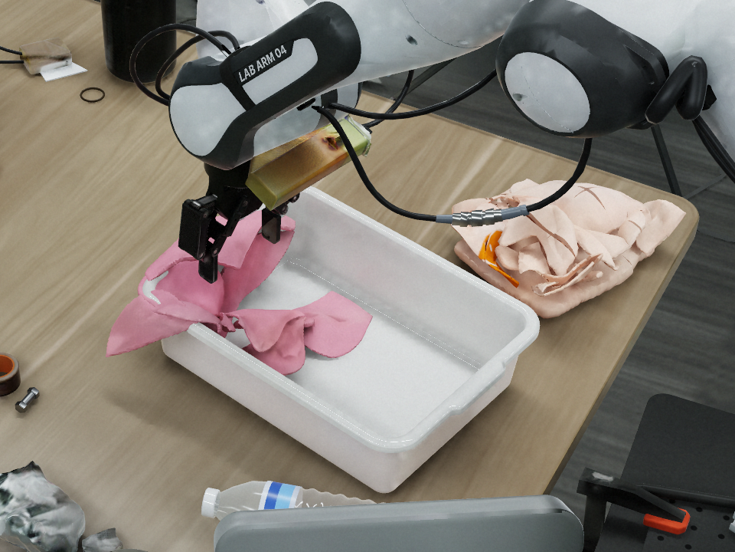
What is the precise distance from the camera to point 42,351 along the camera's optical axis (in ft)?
5.63

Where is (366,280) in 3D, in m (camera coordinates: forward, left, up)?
(1.799, 0.001, -0.005)

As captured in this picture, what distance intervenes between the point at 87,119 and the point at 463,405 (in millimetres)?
748

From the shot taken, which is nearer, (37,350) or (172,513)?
(172,513)

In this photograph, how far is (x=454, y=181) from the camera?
2.00 metres

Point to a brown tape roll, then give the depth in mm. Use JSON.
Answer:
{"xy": [5, 366], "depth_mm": 1682}

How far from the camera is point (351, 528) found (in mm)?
739

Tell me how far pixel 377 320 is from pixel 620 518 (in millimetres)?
394

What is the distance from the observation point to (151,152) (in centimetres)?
200.4

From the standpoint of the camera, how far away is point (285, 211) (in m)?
1.66

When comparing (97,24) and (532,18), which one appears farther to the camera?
(97,24)

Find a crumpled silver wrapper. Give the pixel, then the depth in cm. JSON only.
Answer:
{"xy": [40, 506], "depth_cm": 148.7}

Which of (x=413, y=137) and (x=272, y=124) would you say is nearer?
(x=272, y=124)

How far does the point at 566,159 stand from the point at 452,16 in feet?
2.95

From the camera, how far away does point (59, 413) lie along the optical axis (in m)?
1.65

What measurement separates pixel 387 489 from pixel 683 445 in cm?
30.4

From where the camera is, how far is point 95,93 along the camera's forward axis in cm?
209.4

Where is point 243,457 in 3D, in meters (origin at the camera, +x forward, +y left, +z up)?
(1.618, 0.126, -0.185)

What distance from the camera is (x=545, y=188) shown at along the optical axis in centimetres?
190.6
